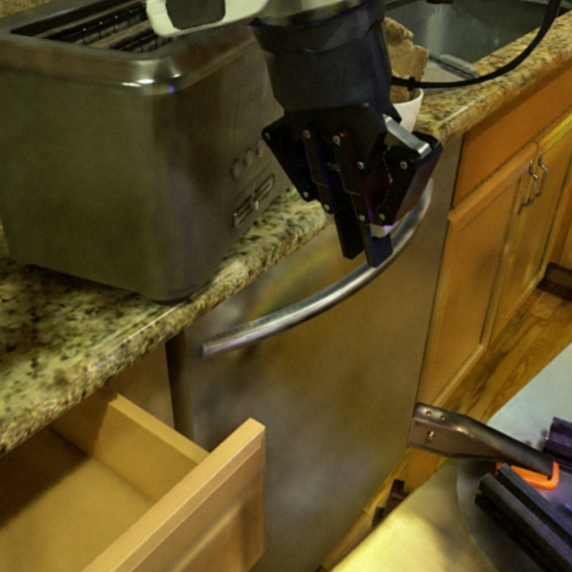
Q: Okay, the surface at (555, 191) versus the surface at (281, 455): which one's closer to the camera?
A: That's the surface at (281, 455).
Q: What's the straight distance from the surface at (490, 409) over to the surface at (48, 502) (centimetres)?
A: I'd say 134.3 cm.
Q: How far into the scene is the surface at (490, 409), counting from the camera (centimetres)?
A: About 169.9 cm from the camera.
